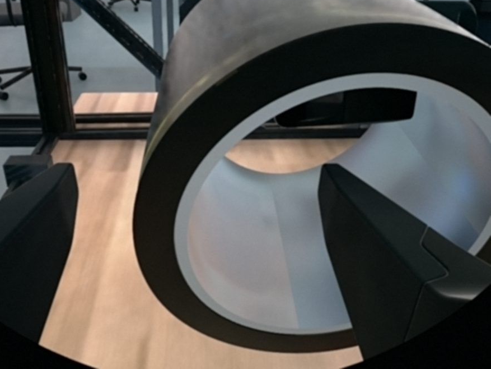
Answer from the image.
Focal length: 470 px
the point at column 223, row 182 left/right from fingers	0.009 m right
end effector to the point at column 223, row 182 axial	0.049 m
